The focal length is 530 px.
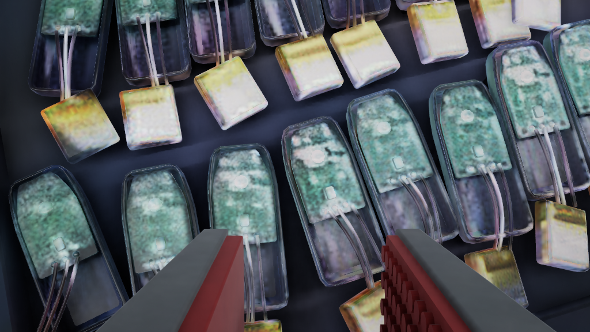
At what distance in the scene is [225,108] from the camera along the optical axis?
15.2cm

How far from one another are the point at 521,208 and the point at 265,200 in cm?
7.1

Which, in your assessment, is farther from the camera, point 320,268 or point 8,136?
point 8,136

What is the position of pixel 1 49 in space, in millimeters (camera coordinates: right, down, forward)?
(-94, -37, 169)

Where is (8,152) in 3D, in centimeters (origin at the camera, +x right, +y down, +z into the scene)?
(-8.8, -0.4, 16.1)

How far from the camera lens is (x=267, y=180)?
0.484 feet

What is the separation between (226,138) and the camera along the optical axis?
0.164m

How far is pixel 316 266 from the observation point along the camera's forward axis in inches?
5.65

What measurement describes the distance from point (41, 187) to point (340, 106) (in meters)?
0.090

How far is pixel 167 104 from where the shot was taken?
15.3 centimetres

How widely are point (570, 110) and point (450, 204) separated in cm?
4.7

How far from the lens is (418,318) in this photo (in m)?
0.069

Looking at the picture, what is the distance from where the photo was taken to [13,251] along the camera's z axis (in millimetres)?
150

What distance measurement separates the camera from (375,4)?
0.550 feet

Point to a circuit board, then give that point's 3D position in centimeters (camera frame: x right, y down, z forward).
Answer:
(53,73), at (-7.4, -2.8, 16.0)

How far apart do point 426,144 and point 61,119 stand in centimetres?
10.3

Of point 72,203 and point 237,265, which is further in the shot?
point 72,203
